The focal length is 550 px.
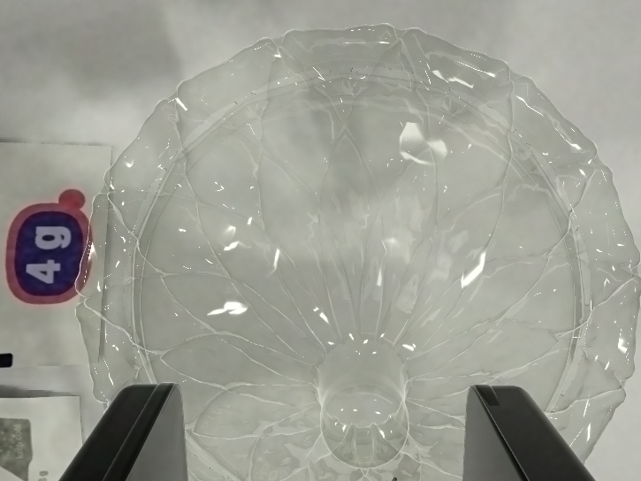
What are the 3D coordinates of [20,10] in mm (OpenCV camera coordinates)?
(-70, -54, 123)

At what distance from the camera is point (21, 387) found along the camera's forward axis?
0.14 metres

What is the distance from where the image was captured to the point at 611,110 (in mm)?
124

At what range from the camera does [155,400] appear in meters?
0.06

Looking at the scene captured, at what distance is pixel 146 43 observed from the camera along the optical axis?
12.4cm

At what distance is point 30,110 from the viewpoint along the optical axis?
0.420ft

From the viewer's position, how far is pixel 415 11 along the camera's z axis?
0.394 feet

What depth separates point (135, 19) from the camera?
4.82 inches

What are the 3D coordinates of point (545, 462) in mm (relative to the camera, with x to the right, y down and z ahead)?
(19, 19, 50)

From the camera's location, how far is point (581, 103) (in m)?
0.12

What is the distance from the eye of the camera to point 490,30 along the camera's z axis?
12.1 centimetres
